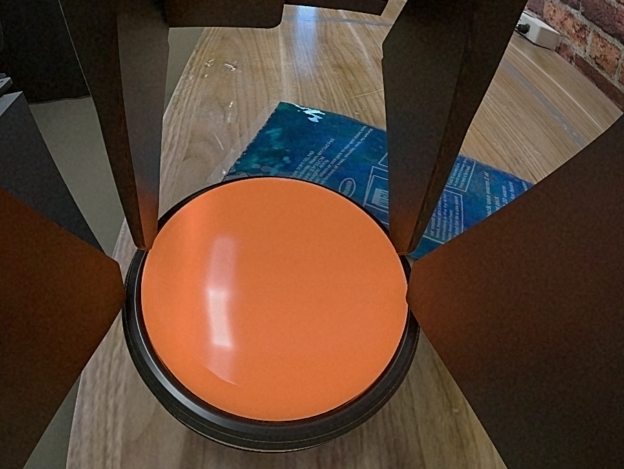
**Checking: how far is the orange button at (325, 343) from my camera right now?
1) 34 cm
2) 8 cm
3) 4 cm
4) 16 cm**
2) 8 cm

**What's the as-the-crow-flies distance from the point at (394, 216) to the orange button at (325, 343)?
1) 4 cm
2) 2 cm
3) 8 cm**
1) 4 cm

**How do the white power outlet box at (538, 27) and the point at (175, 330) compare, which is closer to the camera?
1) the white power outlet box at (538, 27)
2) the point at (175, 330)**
2) the point at (175, 330)

